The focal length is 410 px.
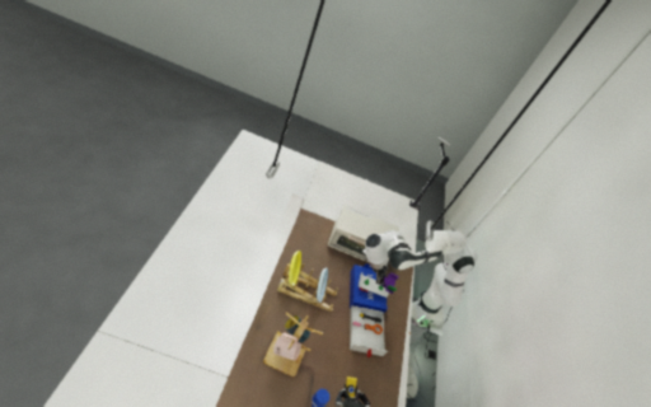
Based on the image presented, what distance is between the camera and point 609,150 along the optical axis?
2123mm

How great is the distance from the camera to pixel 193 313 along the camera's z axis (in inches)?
77.44

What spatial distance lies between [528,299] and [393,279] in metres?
0.824

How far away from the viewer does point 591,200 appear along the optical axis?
82.83 inches

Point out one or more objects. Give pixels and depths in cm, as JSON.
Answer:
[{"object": "drawer", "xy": [364, 341], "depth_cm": 213.6}, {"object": "wooden plate rack", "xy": [312, 280], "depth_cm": 222.4}, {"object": "yellow plate", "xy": [298, 261], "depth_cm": 219.9}, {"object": "pink mug", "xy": [280, 342], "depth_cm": 179.2}]

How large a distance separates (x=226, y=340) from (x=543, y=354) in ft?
4.986

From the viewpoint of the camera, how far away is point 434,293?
2331 mm

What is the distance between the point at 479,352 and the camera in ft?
8.355

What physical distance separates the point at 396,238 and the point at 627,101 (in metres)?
1.473

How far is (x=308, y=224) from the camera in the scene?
2565mm

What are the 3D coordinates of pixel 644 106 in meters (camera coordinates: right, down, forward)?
(1.549, -0.473, 2.009)

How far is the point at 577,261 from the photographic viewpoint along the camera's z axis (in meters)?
2.024

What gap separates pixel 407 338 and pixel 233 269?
1.010 metres

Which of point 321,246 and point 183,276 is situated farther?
point 321,246

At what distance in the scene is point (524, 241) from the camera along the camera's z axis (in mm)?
2564

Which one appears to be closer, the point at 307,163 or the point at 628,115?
the point at 628,115

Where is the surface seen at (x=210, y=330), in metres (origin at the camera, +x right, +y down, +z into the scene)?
(-0.540, 0.594, 1.938)

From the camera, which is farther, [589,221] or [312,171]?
[312,171]
